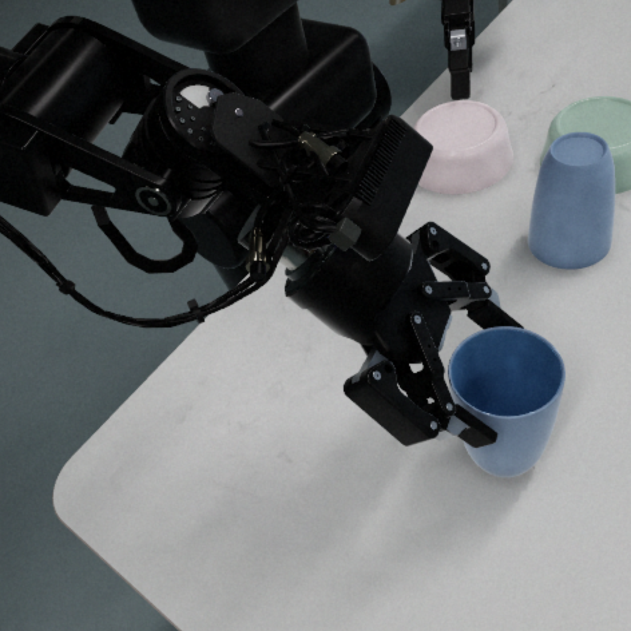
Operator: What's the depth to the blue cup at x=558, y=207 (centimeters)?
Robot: Roughly 62.3 centimetres
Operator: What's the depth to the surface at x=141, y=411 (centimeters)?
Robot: Roughly 65.5 centimetres
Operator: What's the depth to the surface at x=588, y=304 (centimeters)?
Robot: Roughly 63.7 centimetres
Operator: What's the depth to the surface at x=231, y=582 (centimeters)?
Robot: Roughly 53.3 centimetres
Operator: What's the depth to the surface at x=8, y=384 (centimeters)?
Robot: Roughly 174.6 centimetres
